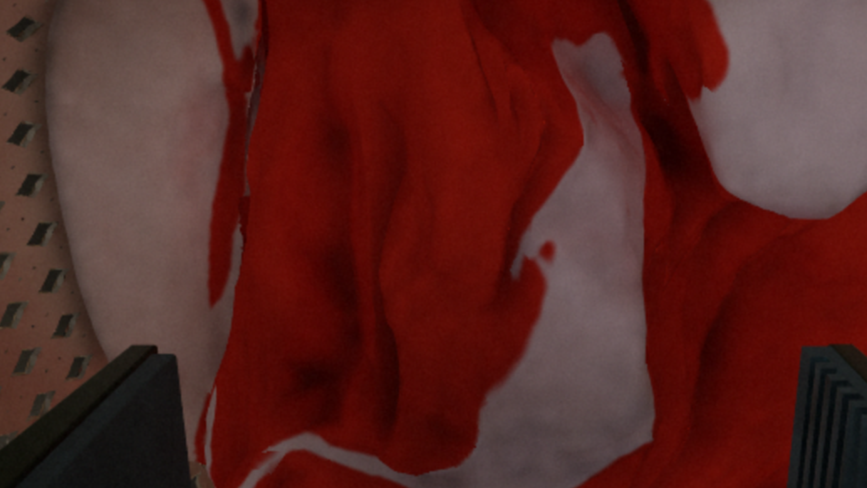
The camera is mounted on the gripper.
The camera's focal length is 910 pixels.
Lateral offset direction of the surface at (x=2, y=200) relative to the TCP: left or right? Left, I think.
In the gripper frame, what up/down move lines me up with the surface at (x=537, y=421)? The TCP, moving up or down in the end effector's frame to center on the surface at (x=537, y=421), needs to go 0.5 in down.
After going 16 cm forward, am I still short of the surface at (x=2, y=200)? Nope.
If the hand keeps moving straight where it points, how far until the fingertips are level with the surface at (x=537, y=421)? Approx. 1.1 in.
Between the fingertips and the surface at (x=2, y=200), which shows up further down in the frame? In the frame, the fingertips appear further down.
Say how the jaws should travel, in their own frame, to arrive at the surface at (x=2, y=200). It's 4.2 in to the left, 0.7 in up and 3.0 in forward in the gripper's frame.
